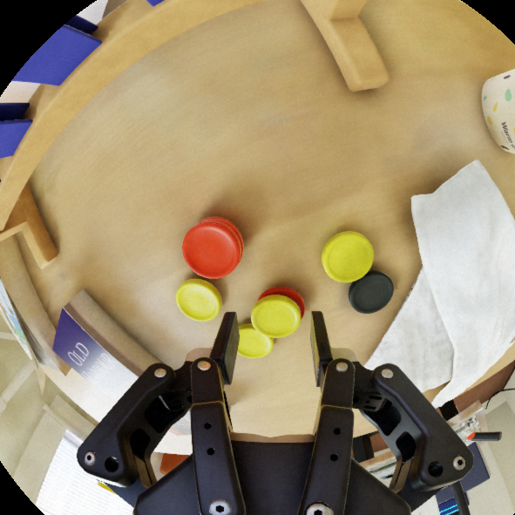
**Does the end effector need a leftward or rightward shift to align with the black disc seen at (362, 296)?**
Right.

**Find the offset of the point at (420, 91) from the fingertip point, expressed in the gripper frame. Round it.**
Right by 9cm, then up by 14cm, then forward by 2cm.

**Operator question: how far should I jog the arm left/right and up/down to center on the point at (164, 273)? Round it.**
Left by 7cm, then up by 2cm.

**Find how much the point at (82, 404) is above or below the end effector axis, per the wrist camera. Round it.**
Down by 25cm.

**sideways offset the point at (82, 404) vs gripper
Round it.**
Left by 36cm.

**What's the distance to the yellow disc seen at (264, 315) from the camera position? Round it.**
14cm.

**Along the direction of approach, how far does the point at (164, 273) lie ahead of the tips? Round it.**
2cm.

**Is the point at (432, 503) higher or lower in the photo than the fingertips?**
Lower.

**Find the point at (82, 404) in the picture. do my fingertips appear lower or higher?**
Higher.

